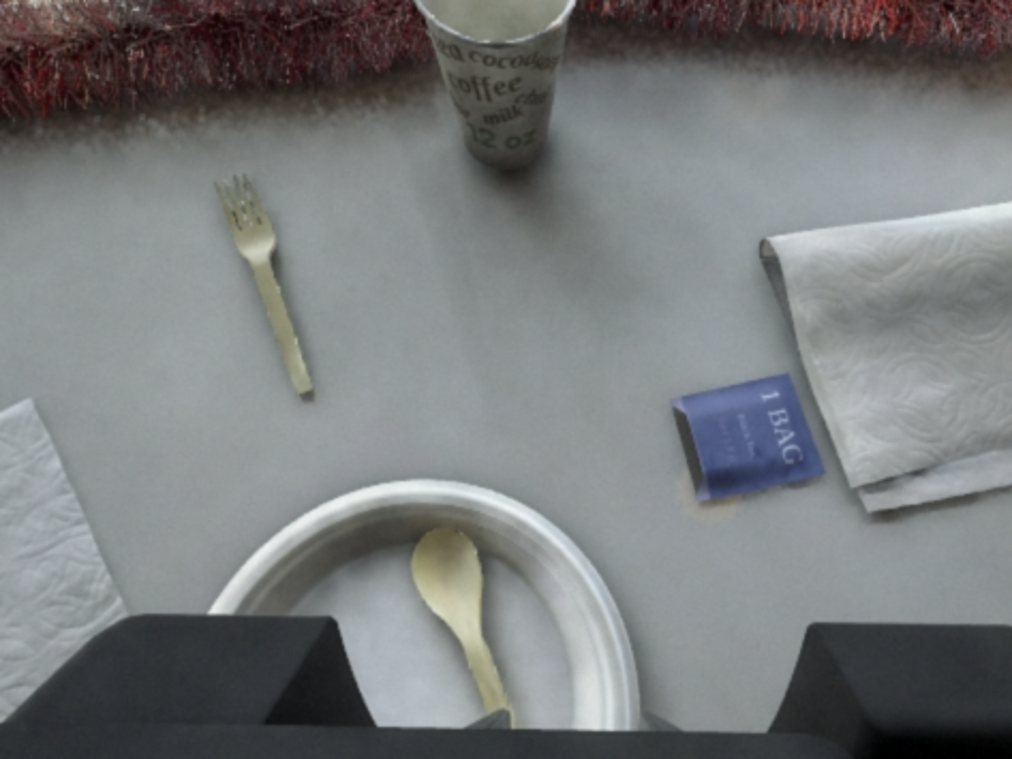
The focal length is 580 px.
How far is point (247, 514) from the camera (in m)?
0.324
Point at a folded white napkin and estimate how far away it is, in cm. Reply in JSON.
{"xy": [936, 353], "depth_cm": 36.8}
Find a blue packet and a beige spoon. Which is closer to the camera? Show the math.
Blue packet: pixel (767, 432), depth ~ 34.9 cm
Beige spoon: pixel (456, 599), depth ~ 30.9 cm
Compare the depths: 30.9 < 34.9
Closer: beige spoon
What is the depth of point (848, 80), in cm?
44.7
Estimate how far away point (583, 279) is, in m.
0.381
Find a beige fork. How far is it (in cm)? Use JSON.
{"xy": [253, 246], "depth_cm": 36.9}
